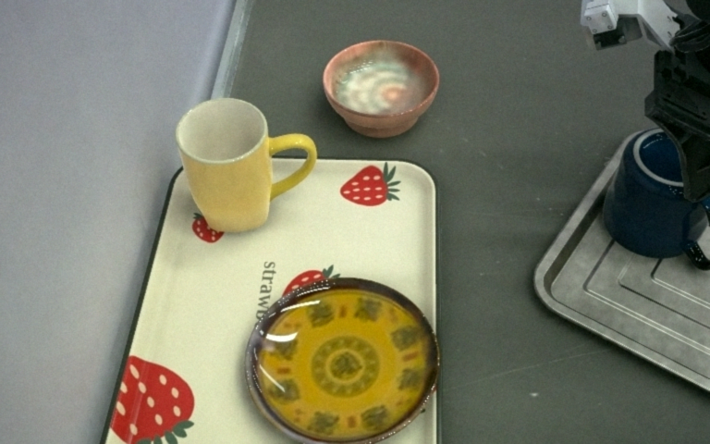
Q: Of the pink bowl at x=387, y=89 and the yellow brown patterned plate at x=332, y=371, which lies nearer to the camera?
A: the yellow brown patterned plate
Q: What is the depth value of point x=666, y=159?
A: around 71.0 cm
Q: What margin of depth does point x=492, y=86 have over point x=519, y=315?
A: around 18.8 cm
